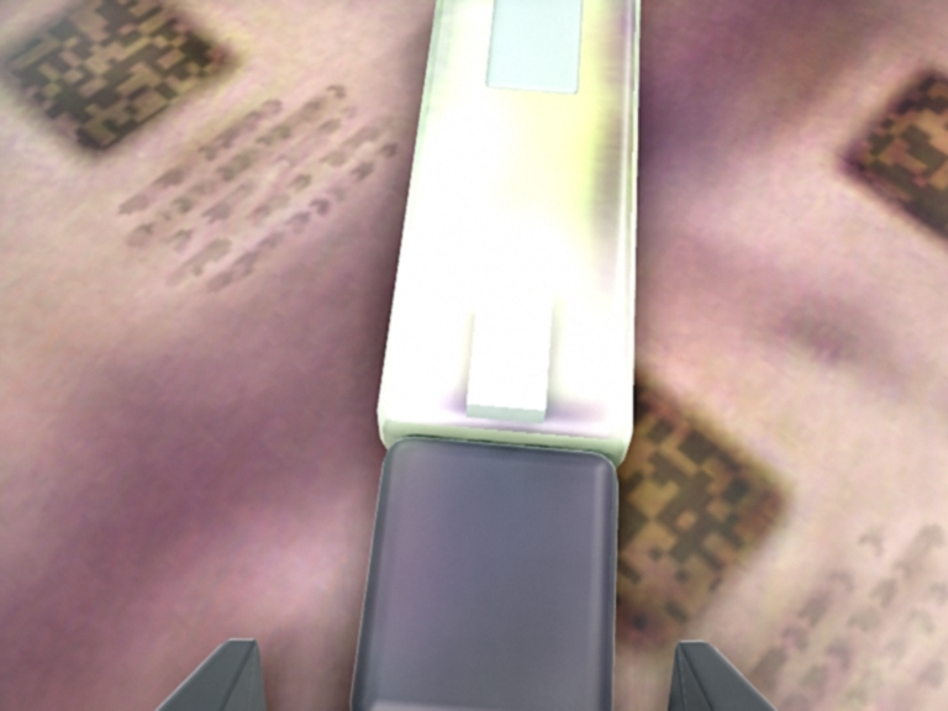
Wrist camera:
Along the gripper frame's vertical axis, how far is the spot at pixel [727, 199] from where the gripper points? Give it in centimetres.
It's 3 centimetres up in the gripper's frame.
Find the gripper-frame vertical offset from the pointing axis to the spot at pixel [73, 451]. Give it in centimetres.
1 centimetre up.
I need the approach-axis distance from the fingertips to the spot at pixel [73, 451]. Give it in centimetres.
3 centimetres.
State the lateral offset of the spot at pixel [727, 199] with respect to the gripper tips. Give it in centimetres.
3 centimetres to the right.
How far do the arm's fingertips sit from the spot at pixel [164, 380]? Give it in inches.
2 inches.
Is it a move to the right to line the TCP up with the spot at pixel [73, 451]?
No.
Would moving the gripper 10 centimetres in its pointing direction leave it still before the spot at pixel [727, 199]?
No.
